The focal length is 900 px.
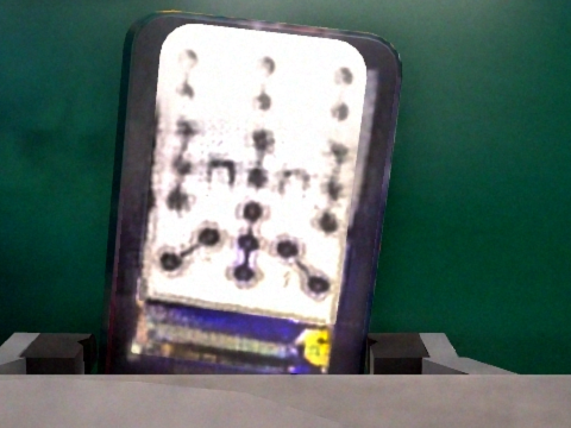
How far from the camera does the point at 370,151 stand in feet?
0.52

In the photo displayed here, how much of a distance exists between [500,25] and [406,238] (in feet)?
0.17

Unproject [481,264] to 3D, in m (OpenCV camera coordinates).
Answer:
(0.045, 0.012, 0.206)

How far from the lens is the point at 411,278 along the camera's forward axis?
20.7cm

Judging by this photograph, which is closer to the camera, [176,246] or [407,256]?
[176,246]

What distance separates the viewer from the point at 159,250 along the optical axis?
6.43 inches

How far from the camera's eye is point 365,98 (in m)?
0.16

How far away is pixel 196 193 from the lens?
161 millimetres

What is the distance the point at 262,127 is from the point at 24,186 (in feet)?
0.24

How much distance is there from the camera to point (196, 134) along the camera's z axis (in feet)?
0.52

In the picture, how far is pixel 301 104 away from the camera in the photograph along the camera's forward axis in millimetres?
158

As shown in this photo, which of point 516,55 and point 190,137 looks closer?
point 190,137

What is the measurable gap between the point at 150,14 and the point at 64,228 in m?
0.07

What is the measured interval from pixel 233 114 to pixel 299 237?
25 millimetres

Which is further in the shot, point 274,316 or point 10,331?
point 10,331

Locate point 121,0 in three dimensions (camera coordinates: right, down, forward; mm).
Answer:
(-36, -47, 200)

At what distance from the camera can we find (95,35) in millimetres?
201
